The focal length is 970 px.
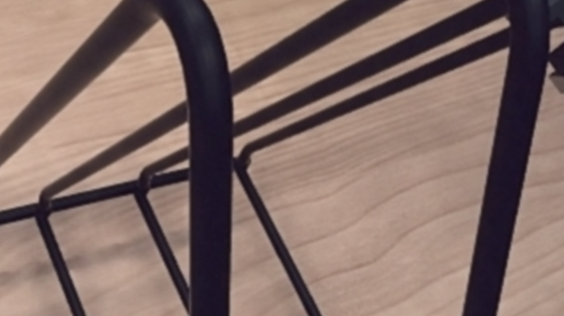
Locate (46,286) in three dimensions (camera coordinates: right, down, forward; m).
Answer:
(-0.068, 0.037, 0.273)

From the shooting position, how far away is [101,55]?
0.295 feet

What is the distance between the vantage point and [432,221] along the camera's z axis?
0.33m

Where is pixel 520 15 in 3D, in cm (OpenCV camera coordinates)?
(2.0, -1.2, 8.6)

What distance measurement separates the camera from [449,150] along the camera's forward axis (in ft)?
1.15

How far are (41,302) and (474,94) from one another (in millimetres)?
185

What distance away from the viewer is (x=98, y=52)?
3.53 inches

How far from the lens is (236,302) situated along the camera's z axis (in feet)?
0.95

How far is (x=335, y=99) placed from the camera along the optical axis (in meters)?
0.35

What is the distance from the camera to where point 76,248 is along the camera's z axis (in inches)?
11.17

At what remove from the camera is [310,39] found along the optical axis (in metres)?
0.12

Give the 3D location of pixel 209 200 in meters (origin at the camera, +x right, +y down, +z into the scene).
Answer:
(-0.006, 0.003, 0.075)

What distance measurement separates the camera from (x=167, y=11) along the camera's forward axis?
73 mm

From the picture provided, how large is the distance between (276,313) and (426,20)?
0.15 m

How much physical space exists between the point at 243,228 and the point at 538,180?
116mm

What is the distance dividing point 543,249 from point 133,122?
0.15 metres
